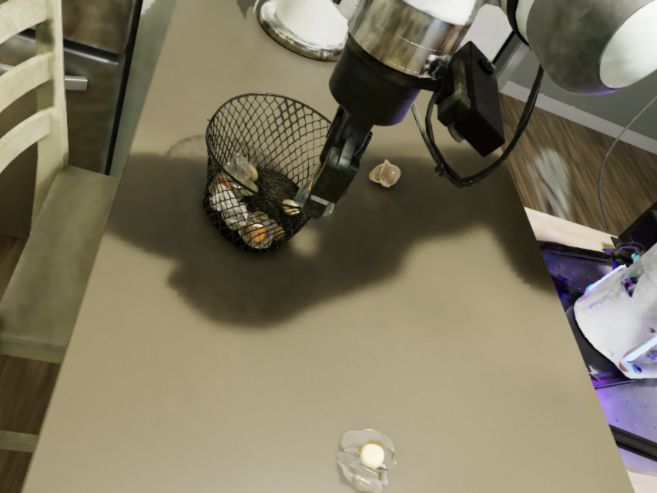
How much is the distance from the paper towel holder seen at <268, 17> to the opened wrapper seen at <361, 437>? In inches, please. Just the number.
31.1
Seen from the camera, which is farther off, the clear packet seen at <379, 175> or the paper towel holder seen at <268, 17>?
paper towel holder
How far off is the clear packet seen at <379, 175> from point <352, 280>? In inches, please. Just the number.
8.4
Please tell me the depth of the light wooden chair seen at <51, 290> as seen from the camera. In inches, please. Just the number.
35.4
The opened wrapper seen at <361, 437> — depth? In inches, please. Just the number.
22.8
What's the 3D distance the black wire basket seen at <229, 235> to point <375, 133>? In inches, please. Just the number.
15.4
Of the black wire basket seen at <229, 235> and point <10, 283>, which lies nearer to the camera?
black wire basket seen at <229, 235>
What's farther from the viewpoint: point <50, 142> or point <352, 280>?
point <50, 142>
